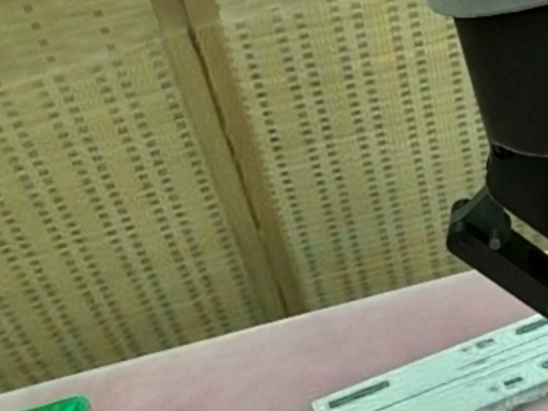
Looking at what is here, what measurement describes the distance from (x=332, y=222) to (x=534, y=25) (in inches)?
26.96

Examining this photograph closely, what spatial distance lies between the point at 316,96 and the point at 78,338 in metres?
0.469

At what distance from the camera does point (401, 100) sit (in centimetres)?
79.2

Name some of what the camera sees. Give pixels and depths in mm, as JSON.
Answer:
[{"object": "white folded laptop stand", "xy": [453, 383], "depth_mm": 431}]

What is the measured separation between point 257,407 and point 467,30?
364mm

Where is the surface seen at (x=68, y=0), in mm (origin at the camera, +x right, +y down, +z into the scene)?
(-199, -201, 724)

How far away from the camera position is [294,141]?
79.9cm

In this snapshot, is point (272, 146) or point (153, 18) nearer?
point (153, 18)

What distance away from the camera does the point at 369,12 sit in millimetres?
742

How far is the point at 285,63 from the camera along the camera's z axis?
757 millimetres

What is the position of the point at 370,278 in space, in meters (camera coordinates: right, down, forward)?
(0.136, 0.101, 0.902)

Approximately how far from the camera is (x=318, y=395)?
0.481 metres

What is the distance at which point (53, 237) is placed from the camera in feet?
2.827

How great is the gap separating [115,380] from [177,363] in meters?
0.052

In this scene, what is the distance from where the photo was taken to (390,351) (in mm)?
501

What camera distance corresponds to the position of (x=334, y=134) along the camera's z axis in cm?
80.1
